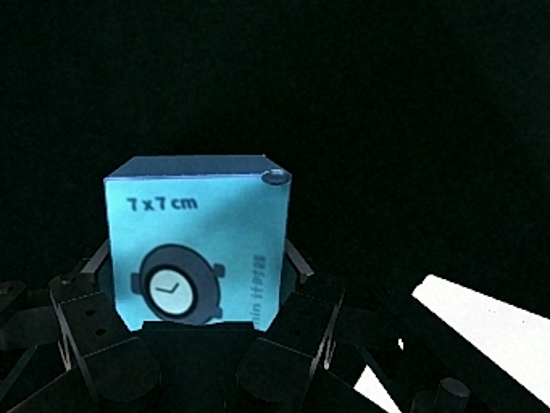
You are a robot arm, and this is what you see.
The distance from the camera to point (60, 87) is 6.6 inches.
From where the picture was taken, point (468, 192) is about 10.2 inches away.
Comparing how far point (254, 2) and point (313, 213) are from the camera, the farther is point (313, 213).
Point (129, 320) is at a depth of 4.9 inches.
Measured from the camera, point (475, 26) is 9.0 inches away.
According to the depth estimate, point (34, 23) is 6.2 inches from the camera.
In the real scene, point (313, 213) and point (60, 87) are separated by 7.2 inches, point to point.
